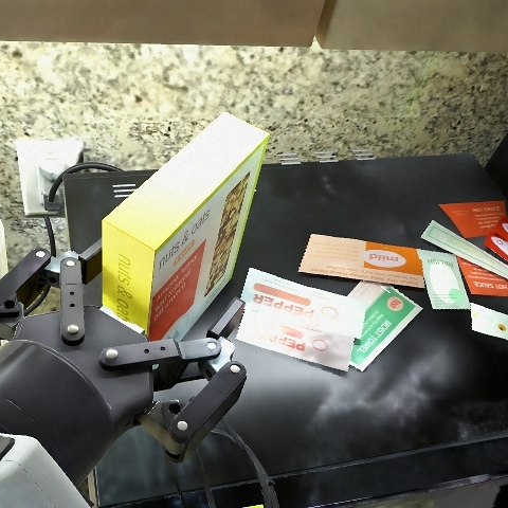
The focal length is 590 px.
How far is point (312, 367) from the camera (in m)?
0.478
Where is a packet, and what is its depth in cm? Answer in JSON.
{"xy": [271, 286], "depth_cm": 52.3}
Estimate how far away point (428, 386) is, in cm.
48.1
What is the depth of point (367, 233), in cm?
58.6
